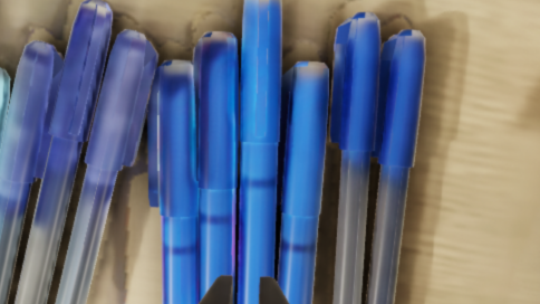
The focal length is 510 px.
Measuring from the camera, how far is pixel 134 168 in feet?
0.53

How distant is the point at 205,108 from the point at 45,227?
0.06 meters

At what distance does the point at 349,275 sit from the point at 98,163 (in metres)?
0.08

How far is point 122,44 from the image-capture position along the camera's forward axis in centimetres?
14.8

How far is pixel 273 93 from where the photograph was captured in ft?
0.50

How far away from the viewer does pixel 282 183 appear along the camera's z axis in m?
0.16

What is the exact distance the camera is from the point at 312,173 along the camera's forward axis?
154 mm

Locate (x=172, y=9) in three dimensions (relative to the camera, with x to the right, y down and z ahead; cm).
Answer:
(-3.1, -4.4, 16.0)

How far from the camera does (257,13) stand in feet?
0.49

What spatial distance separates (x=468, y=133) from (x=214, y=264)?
0.305ft

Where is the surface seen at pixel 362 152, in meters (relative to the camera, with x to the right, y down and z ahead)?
(0.028, 0.000, 0.156)

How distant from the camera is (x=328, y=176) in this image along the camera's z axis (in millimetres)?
167

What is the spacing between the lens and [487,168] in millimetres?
170

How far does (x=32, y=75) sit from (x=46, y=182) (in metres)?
0.03
